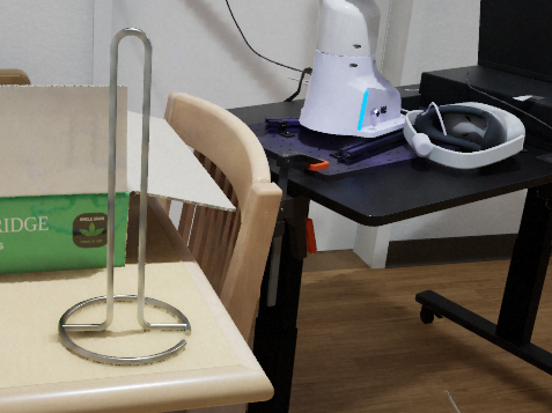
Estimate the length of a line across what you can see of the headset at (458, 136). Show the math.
Physical size ~ 21.1 cm
Edges: (408, 143), (524, 128)
Apparent size = sqrt((524 - 408)**2 + (143 - 128)**2) = 117 px
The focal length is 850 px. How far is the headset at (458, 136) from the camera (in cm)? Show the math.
Distance from the camera = focal length * physical size / apparent size = 850 * 21.1 / 117 = 153.3 cm
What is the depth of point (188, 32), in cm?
252.9
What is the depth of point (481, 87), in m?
1.786
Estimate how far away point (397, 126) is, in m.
1.596
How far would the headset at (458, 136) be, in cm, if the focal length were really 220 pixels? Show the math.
Distance from the camera = focal length * physical size / apparent size = 220 * 21.1 / 117 = 39.7 cm
